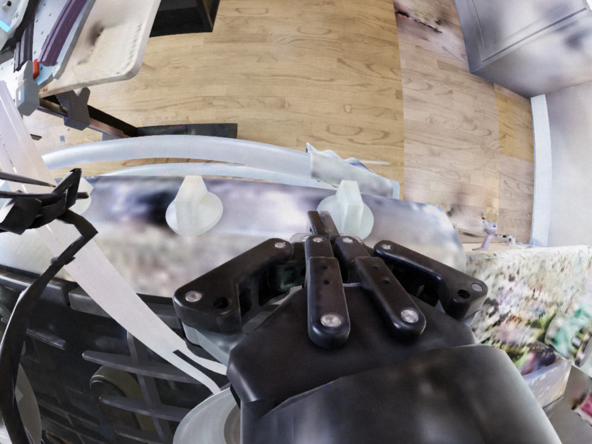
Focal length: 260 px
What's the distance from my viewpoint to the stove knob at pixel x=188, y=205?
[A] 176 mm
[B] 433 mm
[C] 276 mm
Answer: [A] 176 mm
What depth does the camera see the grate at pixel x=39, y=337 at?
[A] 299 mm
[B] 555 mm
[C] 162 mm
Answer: [C] 162 mm
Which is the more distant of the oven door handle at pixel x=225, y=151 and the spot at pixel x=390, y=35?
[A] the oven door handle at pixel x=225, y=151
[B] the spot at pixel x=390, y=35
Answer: [B] the spot at pixel x=390, y=35
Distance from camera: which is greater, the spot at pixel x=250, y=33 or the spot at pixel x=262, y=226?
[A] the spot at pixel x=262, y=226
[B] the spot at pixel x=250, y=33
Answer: [B] the spot at pixel x=250, y=33
